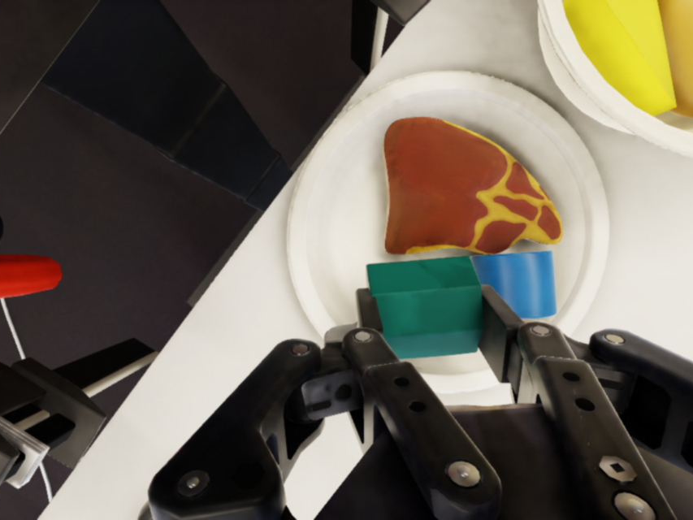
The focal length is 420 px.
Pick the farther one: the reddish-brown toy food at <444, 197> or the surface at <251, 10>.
That would be the surface at <251, 10>.
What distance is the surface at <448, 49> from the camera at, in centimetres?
About 21.1 centimetres from the camera.
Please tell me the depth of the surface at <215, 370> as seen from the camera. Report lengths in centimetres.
21.2 centimetres from the camera.
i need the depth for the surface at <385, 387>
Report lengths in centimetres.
9.2 centimetres, roughly.
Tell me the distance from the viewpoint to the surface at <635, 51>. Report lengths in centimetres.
16.8 centimetres or so.
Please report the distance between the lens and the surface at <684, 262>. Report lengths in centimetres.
It's roughly 21.2 centimetres from the lens.
